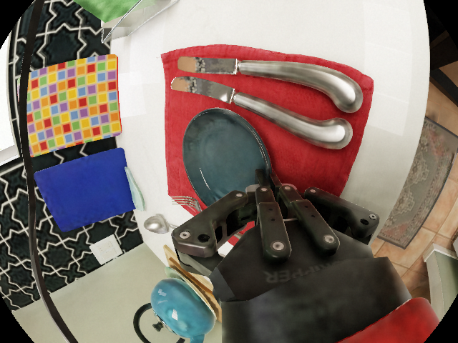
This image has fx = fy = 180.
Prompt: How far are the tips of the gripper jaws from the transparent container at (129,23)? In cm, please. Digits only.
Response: 33.3

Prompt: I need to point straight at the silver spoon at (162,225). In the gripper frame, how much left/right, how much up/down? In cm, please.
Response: left by 20.4; down by 22.7

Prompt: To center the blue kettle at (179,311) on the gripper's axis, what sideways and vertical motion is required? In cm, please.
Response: left by 14.6; down by 34.9

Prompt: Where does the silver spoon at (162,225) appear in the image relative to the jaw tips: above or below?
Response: below

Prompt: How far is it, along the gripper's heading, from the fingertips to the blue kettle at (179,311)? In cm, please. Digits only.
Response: 0.8

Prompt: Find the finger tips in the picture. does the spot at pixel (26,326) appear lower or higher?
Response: lower

